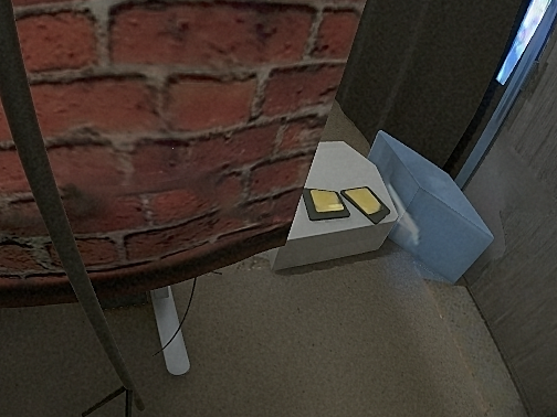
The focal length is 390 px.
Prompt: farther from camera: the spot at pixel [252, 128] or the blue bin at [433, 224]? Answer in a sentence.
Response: The blue bin at [433, 224] is the more distant one.

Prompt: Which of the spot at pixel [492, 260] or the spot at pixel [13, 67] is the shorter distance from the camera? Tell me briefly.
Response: Closer: the spot at pixel [13, 67]

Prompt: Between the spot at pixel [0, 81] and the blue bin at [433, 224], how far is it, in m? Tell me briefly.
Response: About 1.51 meters.

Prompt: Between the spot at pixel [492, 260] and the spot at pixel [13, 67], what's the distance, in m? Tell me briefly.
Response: roughly 1.63 meters

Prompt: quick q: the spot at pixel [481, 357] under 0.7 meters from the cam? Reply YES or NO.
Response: NO.

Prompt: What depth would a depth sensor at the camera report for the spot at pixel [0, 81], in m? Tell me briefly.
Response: 0.21 meters or so.

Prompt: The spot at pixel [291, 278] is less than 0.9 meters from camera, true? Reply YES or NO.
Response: NO.

